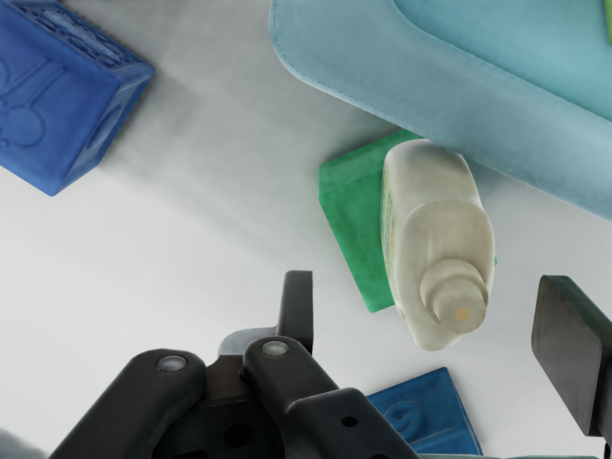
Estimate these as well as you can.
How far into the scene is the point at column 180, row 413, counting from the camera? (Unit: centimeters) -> Relative to the camera, the point at column 180, row 413 sits at a depth of 10.8 centimeters.
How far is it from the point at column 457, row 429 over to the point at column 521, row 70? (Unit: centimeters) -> The point at column 457, row 429 and the point at column 521, row 70 are 15.2 centimeters apart.
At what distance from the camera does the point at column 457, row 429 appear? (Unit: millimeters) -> The distance from the camera to the point at column 457, row 429 is 285 millimeters.
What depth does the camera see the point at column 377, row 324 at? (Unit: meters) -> Seen from the camera, the point at column 377, row 324 lies at a depth of 0.326 meters.
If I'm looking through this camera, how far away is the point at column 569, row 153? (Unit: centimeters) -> The depth of the point at column 569, row 153 is 19.7 centimeters.
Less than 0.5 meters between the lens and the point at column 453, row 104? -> Yep.
